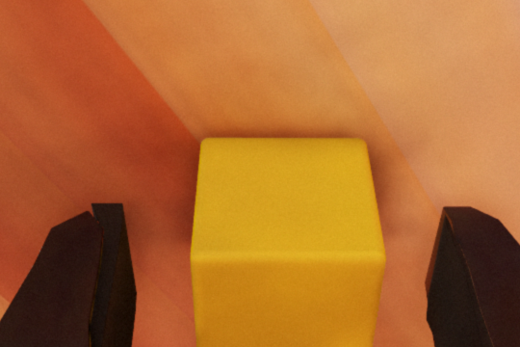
Sideways distance, fingertips to point (143, 45)? -> left: 23 mm
Current distance from fingertips to point (44, 105)? -> about 48 mm
How far does the hand have to reach forward to get level with point (143, 45)? -> about 12 mm
